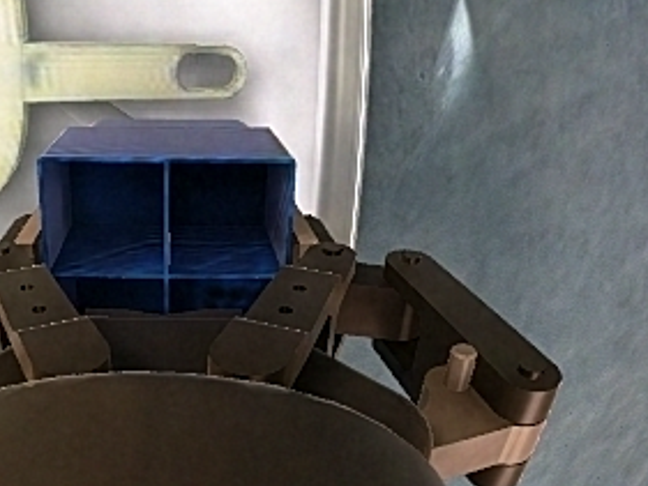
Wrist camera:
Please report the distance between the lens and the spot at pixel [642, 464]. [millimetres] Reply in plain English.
I'd estimate 400 millimetres.
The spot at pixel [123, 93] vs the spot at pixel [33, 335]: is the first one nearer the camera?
nope
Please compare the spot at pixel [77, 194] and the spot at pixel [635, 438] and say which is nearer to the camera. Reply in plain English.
The spot at pixel [77, 194] is nearer.
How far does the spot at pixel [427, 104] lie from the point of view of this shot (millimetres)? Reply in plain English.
About 232 millimetres.
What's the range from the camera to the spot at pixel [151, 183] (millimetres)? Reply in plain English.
Roughly 167 millimetres.
